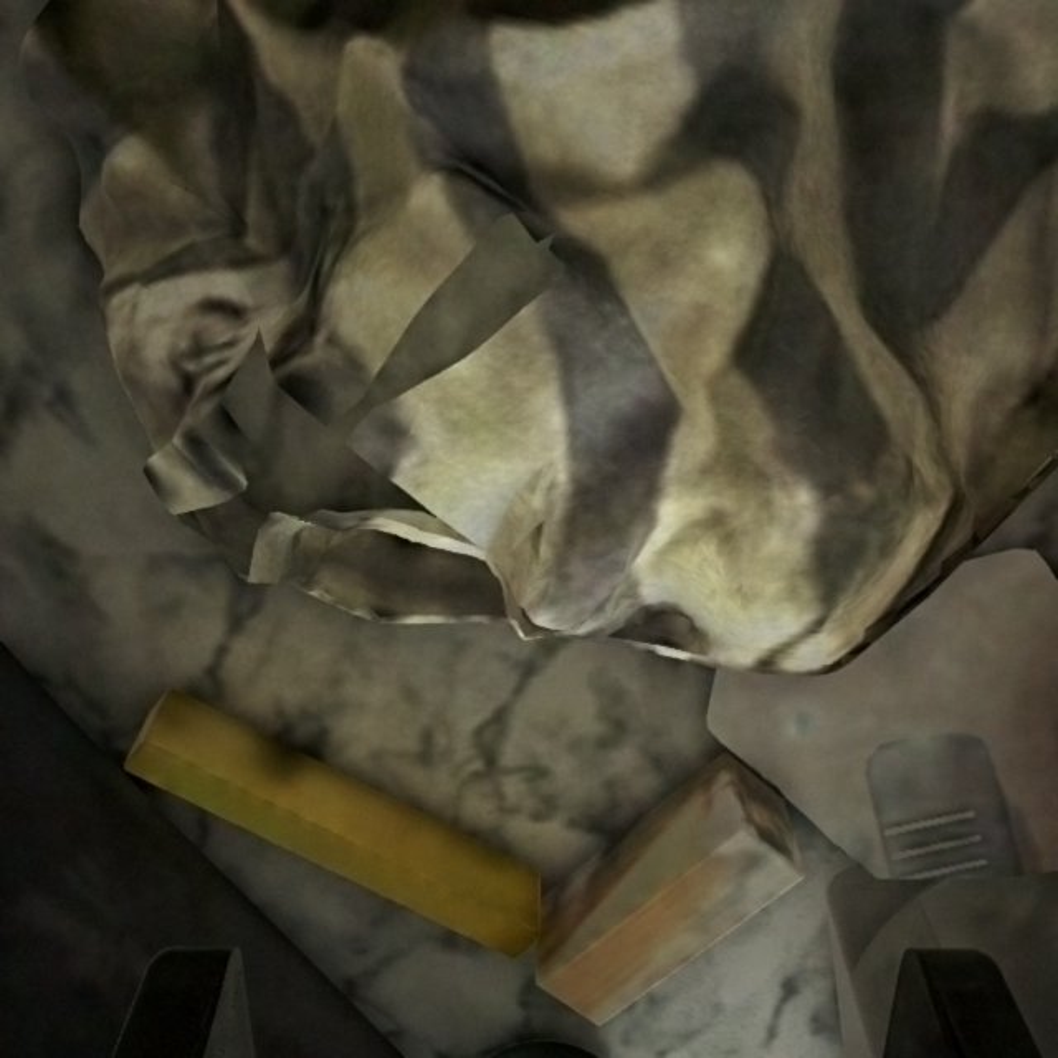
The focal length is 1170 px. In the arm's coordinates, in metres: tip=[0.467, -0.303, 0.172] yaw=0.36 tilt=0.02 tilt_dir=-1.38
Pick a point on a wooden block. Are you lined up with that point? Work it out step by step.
Wooden block: pixel (733, 838)
Going straight down, the gripper lands at: (551, 482)
Error right in the image ≈ 0.046 m
Error up in the image ≈ -0.118 m
Image right, in the arm's axes = (cos(yaw), sin(yaw)) = (cos(0.36), sin(0.36)) = (0.936, 0.352)
Image up, in the arm's axes = (-sin(yaw), cos(yaw)) = (-0.352, 0.936)
Move = error right × image right + error up × image up = 0.046 × (0.936, 0.352) + (-0.118) × (-0.352, 0.936) = (0.085, -0.094) m
Goal = tip + move = (0.467, -0.303) + (0.085, -0.094) = (0.552, -0.397) m
Distance to move = √(0.085² + (-0.094)²) = 0.127 m
Lined up (within 0.02 m)? 0.127 ≥ 0.02, so no
